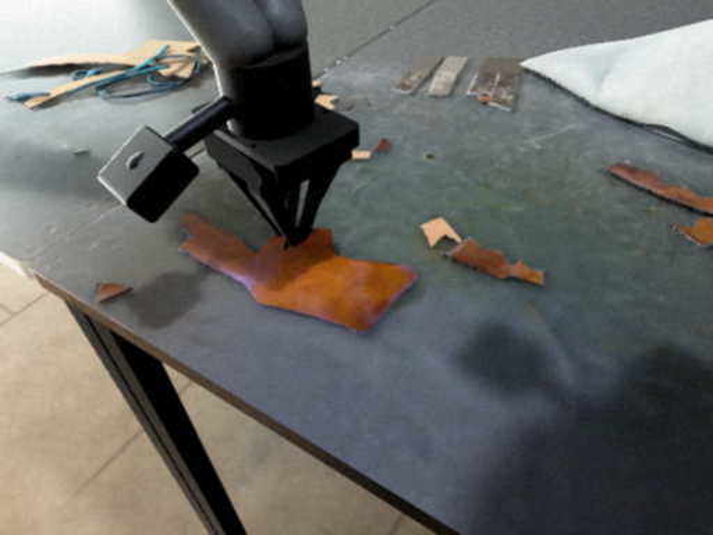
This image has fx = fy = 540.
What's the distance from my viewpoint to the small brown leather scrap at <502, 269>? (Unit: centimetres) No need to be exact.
40 centimeters
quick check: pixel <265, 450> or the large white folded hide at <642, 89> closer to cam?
the large white folded hide at <642, 89>
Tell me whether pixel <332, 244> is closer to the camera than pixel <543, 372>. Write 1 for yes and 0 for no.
0
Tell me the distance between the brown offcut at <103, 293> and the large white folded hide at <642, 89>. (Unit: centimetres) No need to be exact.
53 centimeters
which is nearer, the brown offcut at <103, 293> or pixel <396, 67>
the brown offcut at <103, 293>
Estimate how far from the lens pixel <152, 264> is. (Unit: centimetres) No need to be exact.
43 centimeters
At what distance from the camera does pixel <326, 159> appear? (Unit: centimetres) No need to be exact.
35 centimeters
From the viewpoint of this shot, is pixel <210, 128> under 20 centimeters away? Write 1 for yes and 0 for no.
0
